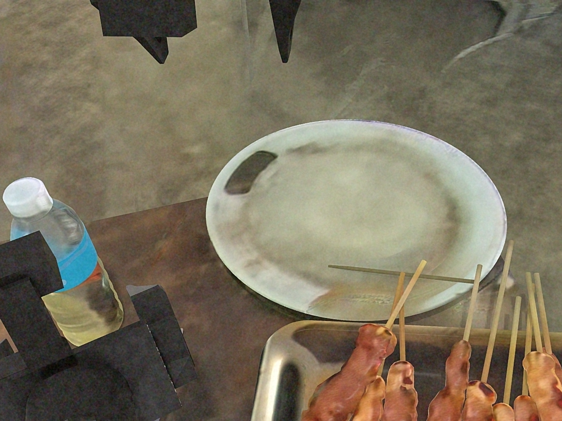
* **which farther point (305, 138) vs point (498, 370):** point (305, 138)
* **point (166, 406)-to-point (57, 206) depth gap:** 10.7 centimeters
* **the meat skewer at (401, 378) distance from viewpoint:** 46.8 centimeters
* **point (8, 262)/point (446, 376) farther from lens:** point (446, 376)
